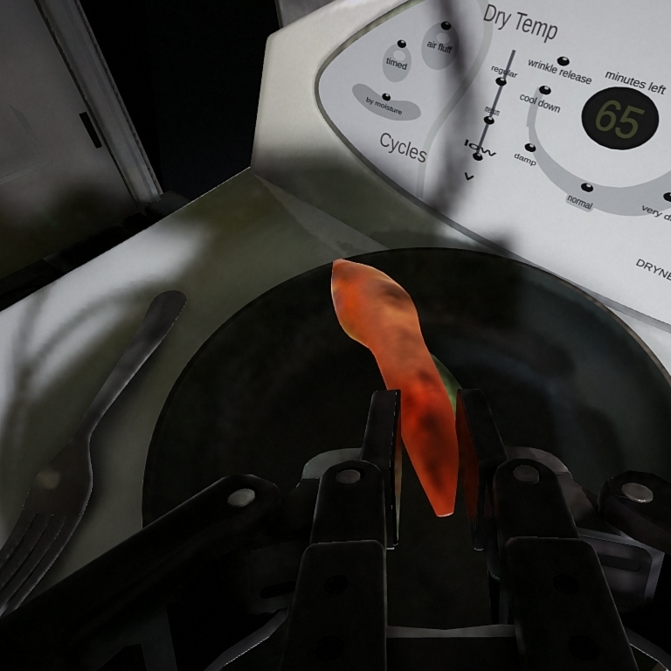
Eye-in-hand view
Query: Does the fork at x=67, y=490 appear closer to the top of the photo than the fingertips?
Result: No.
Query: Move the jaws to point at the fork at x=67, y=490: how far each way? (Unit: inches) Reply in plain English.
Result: Lining the jaws up with the fork at x=67, y=490 requires a translation of 5.8 inches left and 2.4 inches down.
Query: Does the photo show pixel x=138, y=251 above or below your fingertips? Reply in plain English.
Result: In the photo, pixel x=138, y=251 is above the fingertips.
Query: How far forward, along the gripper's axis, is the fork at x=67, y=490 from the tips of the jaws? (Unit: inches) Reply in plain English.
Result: Only counting the approach direction, the fork at x=67, y=490 is forward of the fingertip plane by 2.2 inches.
